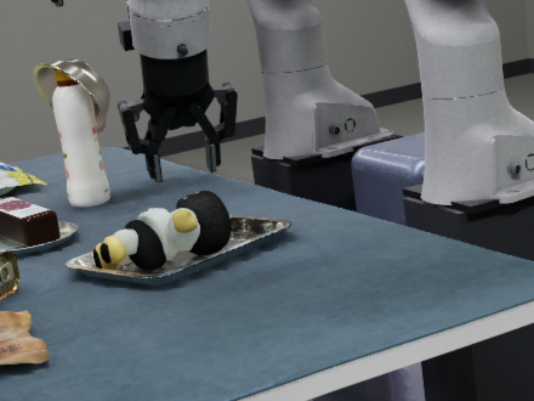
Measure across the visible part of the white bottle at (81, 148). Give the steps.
Physical span ≈ 19.1 cm
Endpoints: (69, 80), (91, 206)
Apparent span = √((91 − 69)² + (206 − 80)²) = 128 px
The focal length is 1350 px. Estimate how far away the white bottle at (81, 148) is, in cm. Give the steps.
Distance = focal length × physical span ÷ apparent span = 1350 × 19.1 ÷ 128 = 201.4 cm
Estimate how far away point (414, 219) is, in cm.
187.9
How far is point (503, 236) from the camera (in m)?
1.817
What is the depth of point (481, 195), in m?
1.790
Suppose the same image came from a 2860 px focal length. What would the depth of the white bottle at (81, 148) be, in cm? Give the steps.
Distance = focal length × physical span ÷ apparent span = 2860 × 19.1 ÷ 128 = 426.8 cm
